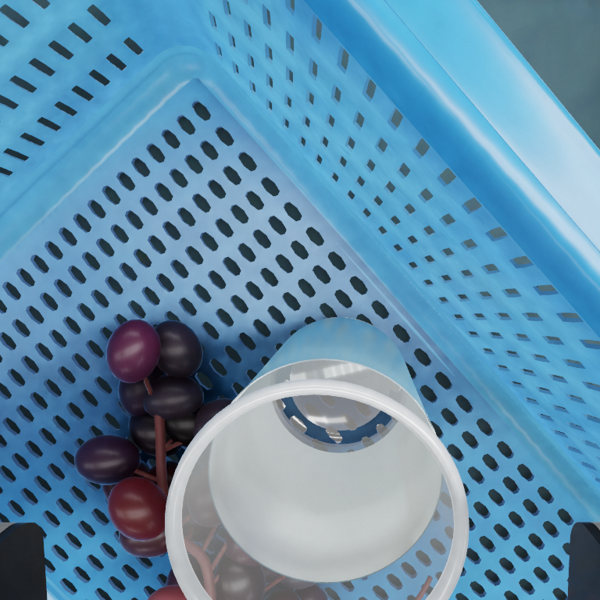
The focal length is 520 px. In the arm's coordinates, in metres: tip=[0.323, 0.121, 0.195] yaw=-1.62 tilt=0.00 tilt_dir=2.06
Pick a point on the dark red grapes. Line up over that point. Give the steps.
Dark red grapes: at (166, 401)
Where the gripper would land: (341, 383)
Offset right in the image ≈ -0.058 m
Offset up in the image ≈ -0.002 m
Image right, in the arm's axes = (cos(yaw), sin(yaw)) = (cos(-1.62), sin(-1.62)) = (-0.049, -0.999)
Image up, in the arm's axes = (-sin(yaw), cos(yaw)) = (0.999, -0.049)
Move = offset right × image right + offset up × image up = -0.058 × (-0.049, -0.999) + (-0.002) × (0.999, -0.049) = (0.001, 0.058) m
Goal = tip + move = (0.323, 0.121) + (0.001, 0.058) = (0.324, 0.179) m
Length of the move = √(0.001² + 0.058²) = 0.058 m
Lined up before the move (within 0.02 m)? 0.058 ≥ 0.02, so no
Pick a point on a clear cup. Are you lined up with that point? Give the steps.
Clear cup: at (365, 525)
Where the gripper would land: (341, 383)
Offset right in the image ≈ 0.009 m
Offset up in the image ≈ -0.023 m
Image right, in the arm's axes = (cos(yaw), sin(yaw)) = (cos(-1.62), sin(-1.62)) = (-0.049, -0.999)
Image up, in the arm's axes = (-sin(yaw), cos(yaw)) = (0.999, -0.049)
Move = offset right × image right + offset up × image up = 0.009 × (-0.049, -0.999) + (-0.023) × (0.999, -0.049) = (-0.023, -0.008) m
Goal = tip + move = (0.323, 0.121) + (-0.023, -0.008) = (0.300, 0.113) m
Length of the move = √((-0.023)² + (-0.008)²) = 0.024 m
Lined up (within 0.02 m)? 0.024 ≥ 0.02, so no
